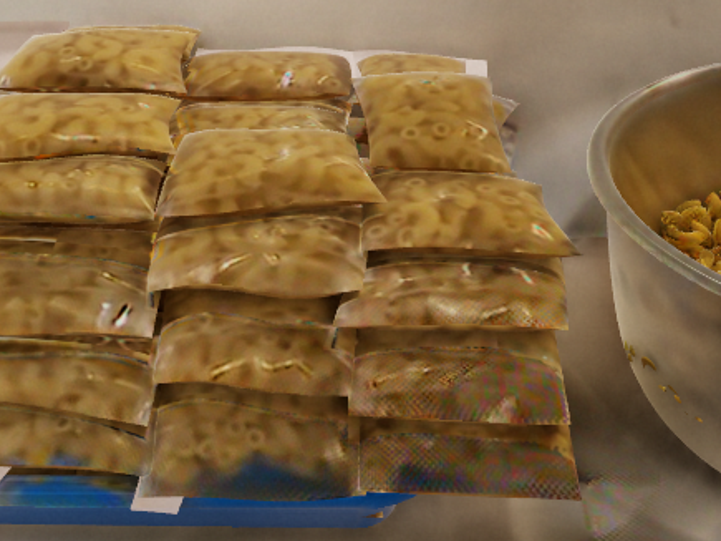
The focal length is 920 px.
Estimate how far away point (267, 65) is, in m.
0.415
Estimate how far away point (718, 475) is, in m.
0.354
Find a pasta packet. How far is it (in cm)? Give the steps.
Position in the image: (514, 213)
Opposite edges: (361, 208), (553, 219)
Span in pixels = sqrt((553 - 361)**2 + (219 - 208)**2) = 192 px
Actual span ~ 6.4 cm
Depth = focal length * actual span / span in pixels = 920 * 6.4 / 192 = 30.7 cm
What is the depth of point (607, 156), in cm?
35.0
